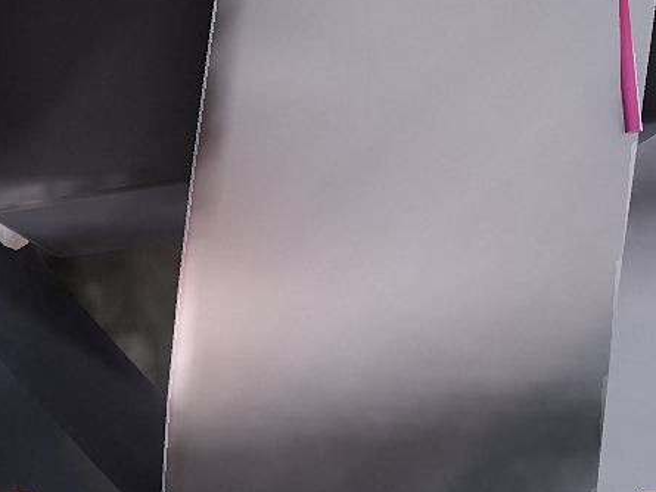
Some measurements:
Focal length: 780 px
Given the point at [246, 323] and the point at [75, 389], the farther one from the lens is the point at [75, 389].
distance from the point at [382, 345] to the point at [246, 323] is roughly 2.4 centimeters
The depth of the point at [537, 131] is 13.5 centimeters.
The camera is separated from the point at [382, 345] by 13.6 centimeters.
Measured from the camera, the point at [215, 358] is 13.5 centimeters away.
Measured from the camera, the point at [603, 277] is 13.6 centimeters away.
